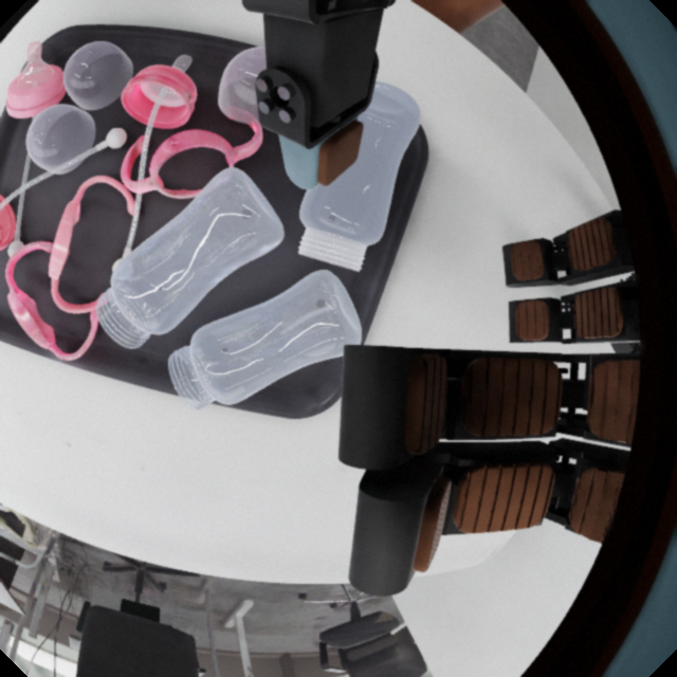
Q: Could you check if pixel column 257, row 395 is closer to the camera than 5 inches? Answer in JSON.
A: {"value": false}
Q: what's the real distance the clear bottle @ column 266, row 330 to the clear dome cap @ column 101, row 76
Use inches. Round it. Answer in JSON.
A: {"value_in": 10}
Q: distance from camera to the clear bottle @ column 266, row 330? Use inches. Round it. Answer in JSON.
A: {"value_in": 8}
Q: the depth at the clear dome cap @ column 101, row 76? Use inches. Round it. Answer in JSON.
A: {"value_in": 5}
